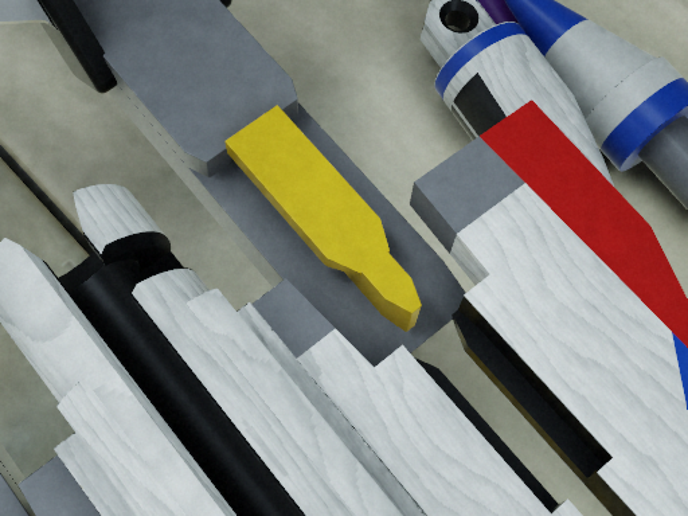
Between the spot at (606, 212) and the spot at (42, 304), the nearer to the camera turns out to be the spot at (42, 304).
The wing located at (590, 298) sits 21.4 cm from the camera.
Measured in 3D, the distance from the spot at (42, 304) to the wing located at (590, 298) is 11.7 cm.
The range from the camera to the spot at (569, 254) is 21.9 cm.
